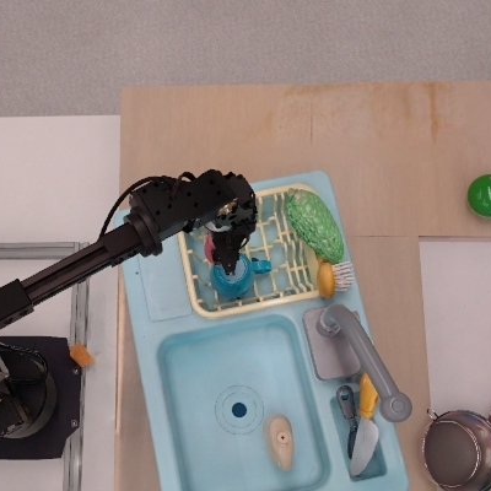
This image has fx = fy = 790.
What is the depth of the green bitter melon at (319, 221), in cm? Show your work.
True span ≈ 4.4 cm
Opposite edges: (299, 235), (331, 214)
Apparent span = sqrt((331 - 299)^2 + (235 - 214)^2) = 38 px
Depth = focal length * true span / apparent span = 790 * 4.4 / 38 = 91.5 cm
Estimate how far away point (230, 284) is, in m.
0.953
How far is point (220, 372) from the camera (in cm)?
97.5
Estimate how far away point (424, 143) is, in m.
1.088
